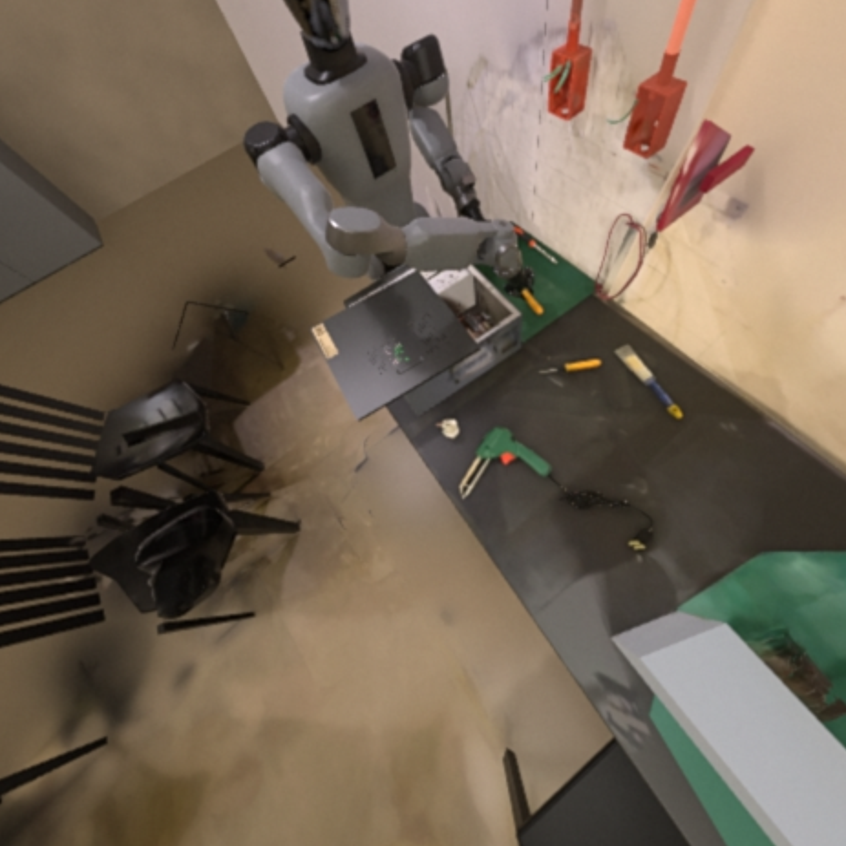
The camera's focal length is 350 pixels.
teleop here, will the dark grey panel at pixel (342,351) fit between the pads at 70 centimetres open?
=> yes
